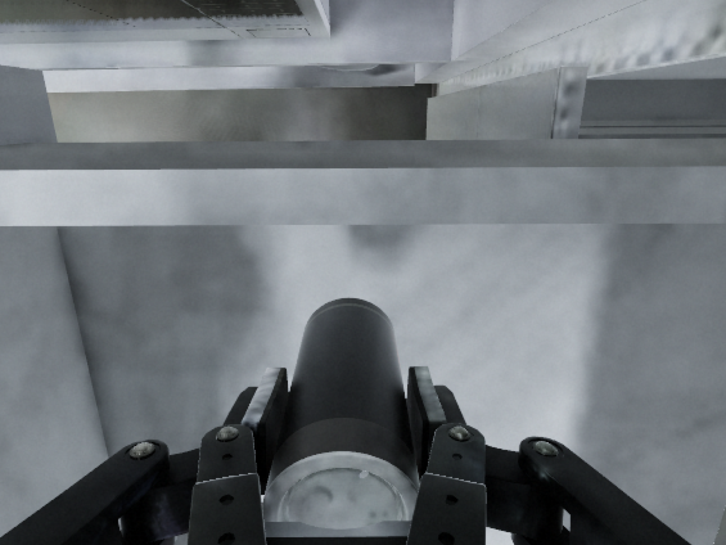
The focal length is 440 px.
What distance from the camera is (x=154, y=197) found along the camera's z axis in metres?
0.125

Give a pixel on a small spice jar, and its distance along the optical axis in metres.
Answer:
[339,345], 0.152 metres

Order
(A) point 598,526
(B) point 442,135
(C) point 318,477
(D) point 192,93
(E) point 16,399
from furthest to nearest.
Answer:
(D) point 192,93 → (B) point 442,135 → (E) point 16,399 → (C) point 318,477 → (A) point 598,526

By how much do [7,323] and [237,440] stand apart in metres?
0.180

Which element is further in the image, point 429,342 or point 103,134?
point 103,134

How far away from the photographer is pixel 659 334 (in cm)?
27.3

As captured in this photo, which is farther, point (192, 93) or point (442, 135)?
point (192, 93)

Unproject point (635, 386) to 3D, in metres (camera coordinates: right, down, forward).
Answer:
(0.172, 0.071, 0.285)

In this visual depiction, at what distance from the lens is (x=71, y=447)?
265mm

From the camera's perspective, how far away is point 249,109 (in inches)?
35.77

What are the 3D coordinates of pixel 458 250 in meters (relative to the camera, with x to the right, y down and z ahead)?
(0.054, -0.013, 0.254)

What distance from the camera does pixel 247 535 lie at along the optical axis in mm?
74

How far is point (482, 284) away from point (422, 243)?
4.4 centimetres

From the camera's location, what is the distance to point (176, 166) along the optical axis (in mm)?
130

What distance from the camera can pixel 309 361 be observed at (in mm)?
150

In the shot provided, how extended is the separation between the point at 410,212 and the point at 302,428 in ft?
0.215

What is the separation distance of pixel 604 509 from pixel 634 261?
210mm

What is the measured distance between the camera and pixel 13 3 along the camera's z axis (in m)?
0.283
